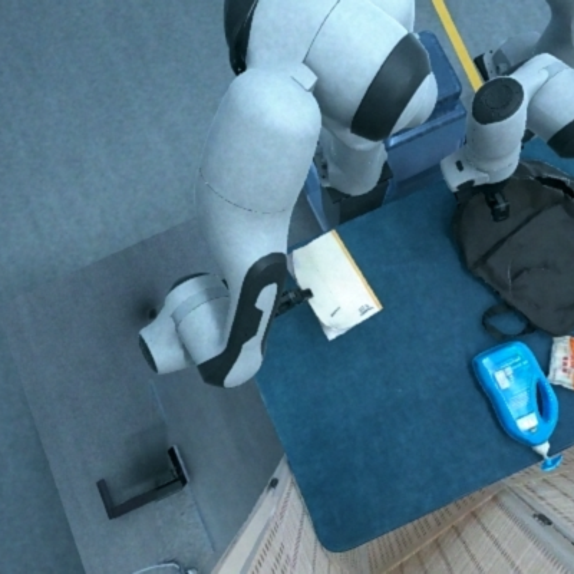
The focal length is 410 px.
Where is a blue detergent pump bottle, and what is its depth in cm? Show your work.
Pixel: (514, 380)
Edges: (495, 346), (545, 441)
Apparent size = √((545 - 495)² + (441 - 346)²) = 107 px
Physical size ≈ 23.4 cm
Depth = focal length × physical size / apparent size = 410 × 23.4 / 107 = 89.7 cm
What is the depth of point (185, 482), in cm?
165.2
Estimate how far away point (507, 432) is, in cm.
92.9
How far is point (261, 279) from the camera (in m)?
0.453
